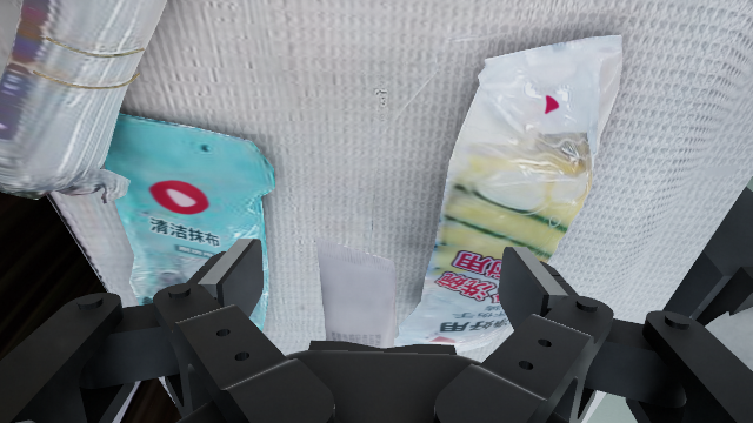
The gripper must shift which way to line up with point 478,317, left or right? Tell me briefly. In this image, point 478,317 sits on the gripper's right.
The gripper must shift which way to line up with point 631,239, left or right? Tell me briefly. In this image, point 631,239 sits on the gripper's right.
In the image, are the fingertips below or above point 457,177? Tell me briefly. The fingertips appear below point 457,177 in the image.
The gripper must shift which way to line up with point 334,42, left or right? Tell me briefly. In this image, point 334,42 sits on the gripper's left.
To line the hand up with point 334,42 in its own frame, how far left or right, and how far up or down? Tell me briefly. It's 3cm left and 9cm up in the gripper's frame.
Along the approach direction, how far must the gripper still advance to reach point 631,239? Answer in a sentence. For the fingertips to be even with point 631,239, the arm must advance 25cm.
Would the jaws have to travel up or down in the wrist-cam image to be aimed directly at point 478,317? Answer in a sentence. In the wrist camera frame, the gripper points at point 478,317 by going down.
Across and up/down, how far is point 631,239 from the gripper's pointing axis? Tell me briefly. It's 25cm right and 9cm down.
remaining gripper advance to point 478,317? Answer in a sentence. The approach depth from the fingertips to point 478,317 is about 20cm.
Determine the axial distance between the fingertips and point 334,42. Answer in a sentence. The forward offset of point 334,42 from the gripper's fingertips along the tool axis is 18cm.
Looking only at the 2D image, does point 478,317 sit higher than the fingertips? No.
